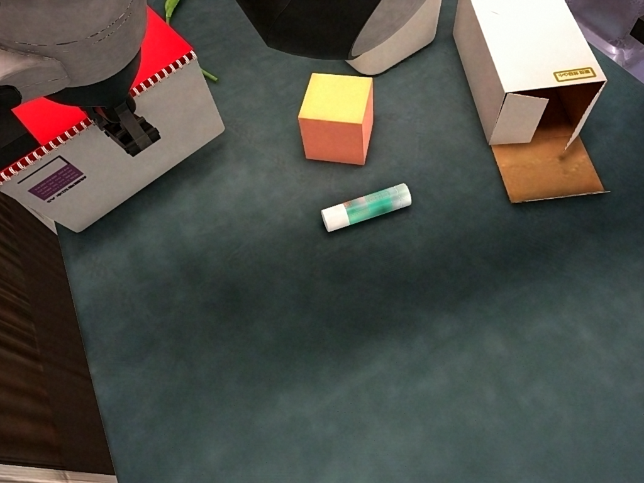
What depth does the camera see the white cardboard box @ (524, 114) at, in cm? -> I'd estimate 48.6 cm.
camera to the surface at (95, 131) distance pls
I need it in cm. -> I'd estimate 42.6 cm.
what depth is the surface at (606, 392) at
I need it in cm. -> That's 39.9 cm.
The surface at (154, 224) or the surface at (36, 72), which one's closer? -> The surface at (36, 72) is closest.
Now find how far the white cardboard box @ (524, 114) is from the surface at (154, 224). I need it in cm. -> They're about 42.0 cm apart.
